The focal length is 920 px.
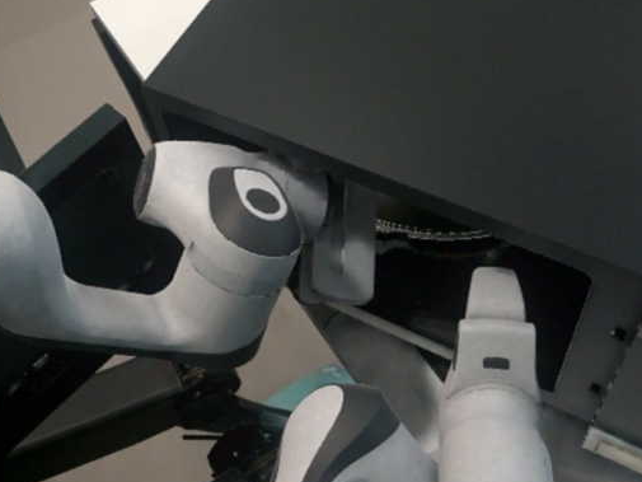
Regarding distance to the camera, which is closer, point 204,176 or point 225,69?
point 204,176

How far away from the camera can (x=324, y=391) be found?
73.8cm

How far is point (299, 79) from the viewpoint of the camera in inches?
33.82

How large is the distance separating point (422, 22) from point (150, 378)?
0.667m

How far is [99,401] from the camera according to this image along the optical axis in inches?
50.30

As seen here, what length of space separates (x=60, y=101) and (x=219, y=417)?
1263mm

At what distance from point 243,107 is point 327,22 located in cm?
12.8

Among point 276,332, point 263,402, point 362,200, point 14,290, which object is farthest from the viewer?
point 276,332

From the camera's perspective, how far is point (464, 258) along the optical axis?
1067mm

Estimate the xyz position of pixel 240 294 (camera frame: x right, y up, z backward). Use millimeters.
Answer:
(-69, -46, -793)

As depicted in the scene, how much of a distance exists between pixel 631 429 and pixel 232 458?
56.5cm

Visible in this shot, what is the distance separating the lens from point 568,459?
38.64 inches

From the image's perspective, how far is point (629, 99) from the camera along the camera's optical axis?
812 mm

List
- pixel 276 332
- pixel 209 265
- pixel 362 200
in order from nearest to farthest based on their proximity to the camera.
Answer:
pixel 209 265 → pixel 362 200 → pixel 276 332

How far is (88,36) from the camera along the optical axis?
243.8 centimetres

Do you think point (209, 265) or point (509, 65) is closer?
point (209, 265)

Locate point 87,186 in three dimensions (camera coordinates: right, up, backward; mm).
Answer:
(-231, 54, -903)

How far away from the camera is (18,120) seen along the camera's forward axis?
90.79 inches

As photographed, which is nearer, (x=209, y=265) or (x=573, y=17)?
(x=209, y=265)

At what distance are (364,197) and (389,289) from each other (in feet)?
0.494

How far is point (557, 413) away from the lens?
1.009m

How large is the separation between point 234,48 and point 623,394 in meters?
0.482

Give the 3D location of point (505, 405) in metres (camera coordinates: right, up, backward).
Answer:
(0.149, -0.133, -0.751)
